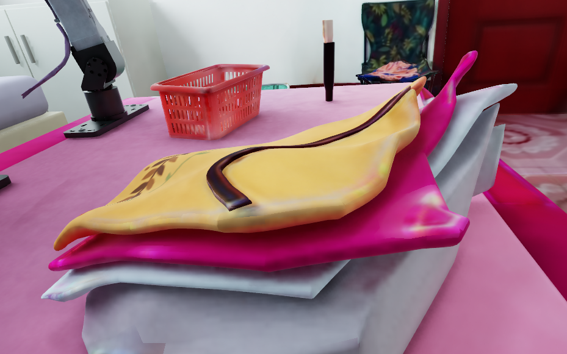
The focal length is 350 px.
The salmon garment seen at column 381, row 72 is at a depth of 2.014 meters.
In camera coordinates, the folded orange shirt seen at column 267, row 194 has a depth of 0.151 meters.
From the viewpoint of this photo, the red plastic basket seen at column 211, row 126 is 0.585 meters away.
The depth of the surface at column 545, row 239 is 0.284 meters.
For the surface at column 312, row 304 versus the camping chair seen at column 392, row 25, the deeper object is the camping chair seen at column 392, row 25.
